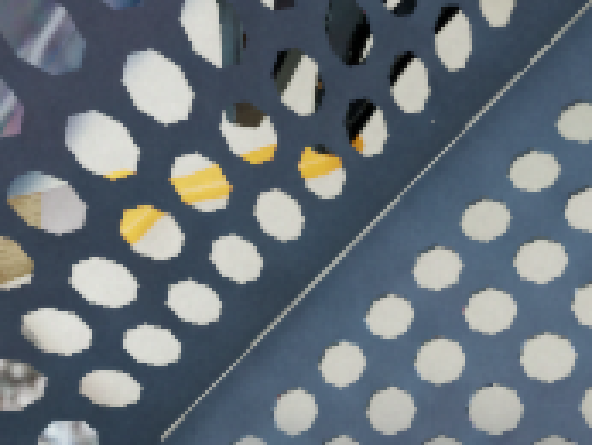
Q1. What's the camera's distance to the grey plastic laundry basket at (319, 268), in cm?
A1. about 30.3 cm

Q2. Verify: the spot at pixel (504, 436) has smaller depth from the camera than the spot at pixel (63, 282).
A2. nope

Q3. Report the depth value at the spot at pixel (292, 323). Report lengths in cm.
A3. about 29.9 cm

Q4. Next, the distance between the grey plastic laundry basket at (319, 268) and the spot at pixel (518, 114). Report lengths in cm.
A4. about 7.1 cm

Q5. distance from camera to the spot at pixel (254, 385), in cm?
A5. about 29.5 cm

